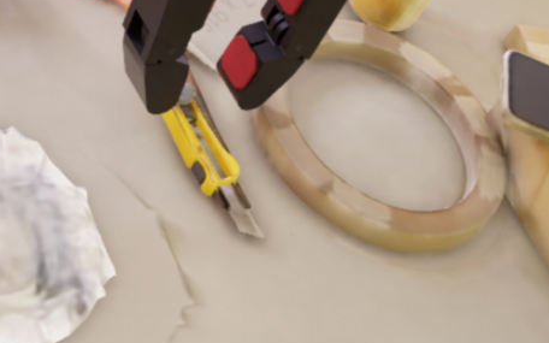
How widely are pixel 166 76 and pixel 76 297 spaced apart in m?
0.180

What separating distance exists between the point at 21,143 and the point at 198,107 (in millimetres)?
154

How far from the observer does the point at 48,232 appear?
1.477 meters

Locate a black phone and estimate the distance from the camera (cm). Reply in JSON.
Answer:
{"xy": [545, 88], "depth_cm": 170.8}

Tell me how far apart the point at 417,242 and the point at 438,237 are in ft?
0.055

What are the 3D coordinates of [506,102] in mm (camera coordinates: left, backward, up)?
(-174, -1675, 52)

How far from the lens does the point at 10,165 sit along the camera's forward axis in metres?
1.499

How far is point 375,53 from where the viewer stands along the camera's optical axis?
1.745 m

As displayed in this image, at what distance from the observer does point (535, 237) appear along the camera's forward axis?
67.20 inches

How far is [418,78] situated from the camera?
1.753 m

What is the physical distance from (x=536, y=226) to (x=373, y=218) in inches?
6.23

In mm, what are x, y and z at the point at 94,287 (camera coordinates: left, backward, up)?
(118, -1461, -76)

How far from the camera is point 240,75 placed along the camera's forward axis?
1.589m

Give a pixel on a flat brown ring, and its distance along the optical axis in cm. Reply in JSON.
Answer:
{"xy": [381, 46], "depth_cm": 174.3}

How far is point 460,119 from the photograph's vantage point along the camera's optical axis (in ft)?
5.709

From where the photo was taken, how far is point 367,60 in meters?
1.751

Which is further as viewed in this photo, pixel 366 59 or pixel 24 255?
pixel 366 59

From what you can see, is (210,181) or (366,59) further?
(366,59)

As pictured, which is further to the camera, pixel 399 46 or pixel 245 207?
pixel 399 46
